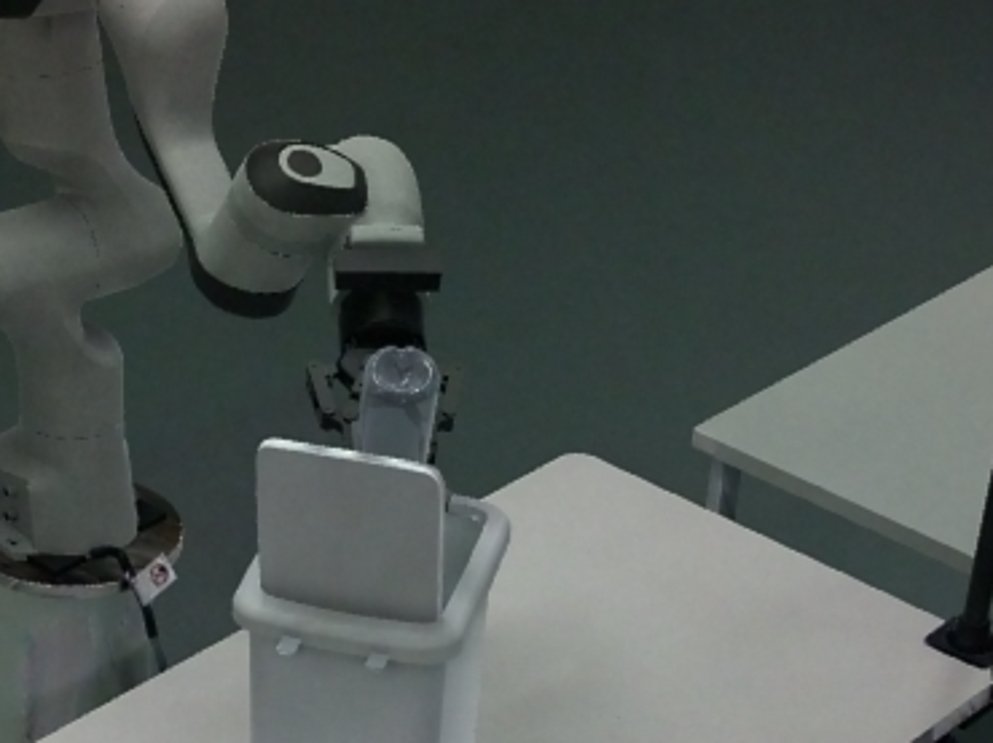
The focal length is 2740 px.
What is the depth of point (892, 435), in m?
3.25
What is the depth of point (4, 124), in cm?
273.1
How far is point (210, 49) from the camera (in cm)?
248.2
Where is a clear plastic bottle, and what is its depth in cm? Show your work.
Location: (387, 417)
Edges: (360, 396), (434, 407)
Size in pixels = sqrt((434 - 360)^2 + (407 - 396)^2) = 75 px
True size ≈ 6.1 cm
Distance from the camera = focal length * true size / size in pixels = 2740 * 6.1 / 75 = 222.9 cm
